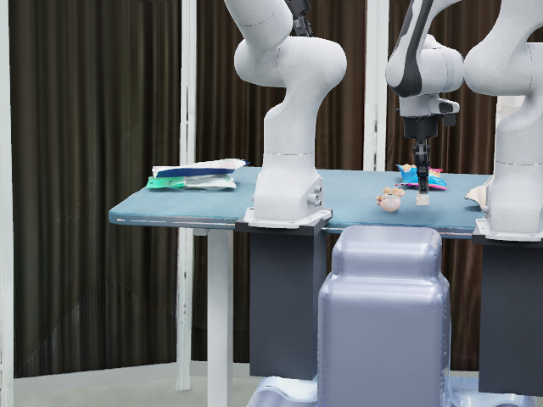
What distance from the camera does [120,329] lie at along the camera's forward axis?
4.87 metres

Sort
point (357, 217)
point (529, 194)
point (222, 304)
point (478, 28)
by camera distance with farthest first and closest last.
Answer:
1. point (478, 28)
2. point (222, 304)
3. point (357, 217)
4. point (529, 194)

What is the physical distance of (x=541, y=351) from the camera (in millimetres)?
3544

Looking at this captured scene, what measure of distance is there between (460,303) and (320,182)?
1310 millimetres

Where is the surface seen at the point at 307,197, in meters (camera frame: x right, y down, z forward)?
(0.077, -0.014, 3.599)

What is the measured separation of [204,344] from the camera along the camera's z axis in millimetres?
4959

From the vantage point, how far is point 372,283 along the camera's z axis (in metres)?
3.30

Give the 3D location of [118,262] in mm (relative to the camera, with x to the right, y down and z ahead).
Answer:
(-438, 169, 4840)

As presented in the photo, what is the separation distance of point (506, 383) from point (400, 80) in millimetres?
681

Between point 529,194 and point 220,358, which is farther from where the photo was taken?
point 220,358

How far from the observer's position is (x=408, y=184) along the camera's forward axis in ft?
13.38

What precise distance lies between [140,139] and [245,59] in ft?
4.07

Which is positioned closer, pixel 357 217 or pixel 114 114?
pixel 357 217

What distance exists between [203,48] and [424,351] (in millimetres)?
1768

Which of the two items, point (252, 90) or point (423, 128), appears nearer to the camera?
point (423, 128)

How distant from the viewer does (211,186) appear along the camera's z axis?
4.04m

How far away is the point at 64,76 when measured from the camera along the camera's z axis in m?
4.69

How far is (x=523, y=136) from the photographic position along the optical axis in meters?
3.49

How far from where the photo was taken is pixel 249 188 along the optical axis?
4.08m

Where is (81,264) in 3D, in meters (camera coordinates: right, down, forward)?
(-0.537, 0.172, 4.799)

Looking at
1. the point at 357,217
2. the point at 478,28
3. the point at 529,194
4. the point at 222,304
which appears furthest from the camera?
the point at 478,28

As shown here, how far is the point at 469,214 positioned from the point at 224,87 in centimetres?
124.3

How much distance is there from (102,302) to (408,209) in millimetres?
1309
